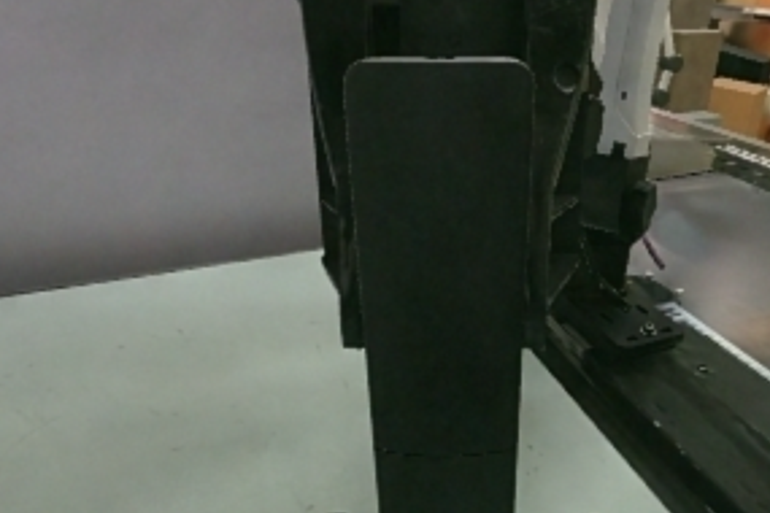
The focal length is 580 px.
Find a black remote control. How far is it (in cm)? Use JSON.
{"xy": [425, 168], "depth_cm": 11.7}
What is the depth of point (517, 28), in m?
0.186
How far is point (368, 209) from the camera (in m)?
0.123
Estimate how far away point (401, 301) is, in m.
0.131
